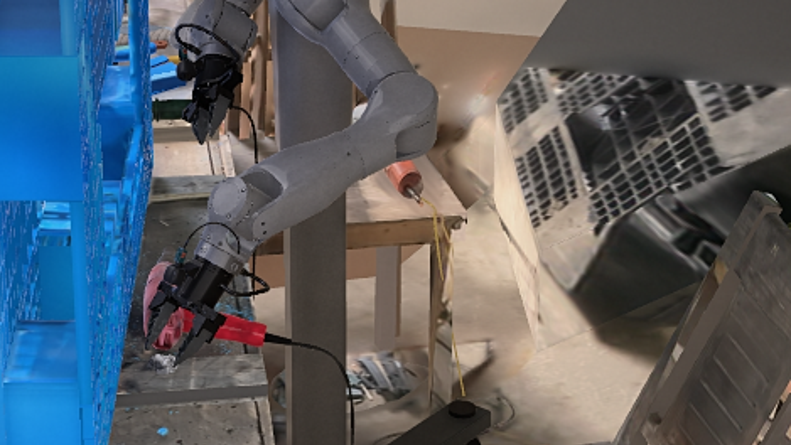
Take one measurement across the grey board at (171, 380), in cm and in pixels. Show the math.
Actual size ~ 22.5 cm
Edges: (118, 384), (266, 374)
Apparent size = sqrt((266 - 118)**2 + (384 - 374)**2) = 148 px
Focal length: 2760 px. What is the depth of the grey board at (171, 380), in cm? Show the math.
Distance = focal length * actual size / apparent size = 2760 * 22.5 / 148 = 419.6 cm
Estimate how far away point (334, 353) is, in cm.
492.3
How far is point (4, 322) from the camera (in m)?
3.78
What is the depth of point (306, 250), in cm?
482.2
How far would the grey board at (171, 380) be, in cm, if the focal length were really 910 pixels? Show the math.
Distance = focal length * actual size / apparent size = 910 * 22.5 / 148 = 138.3 cm
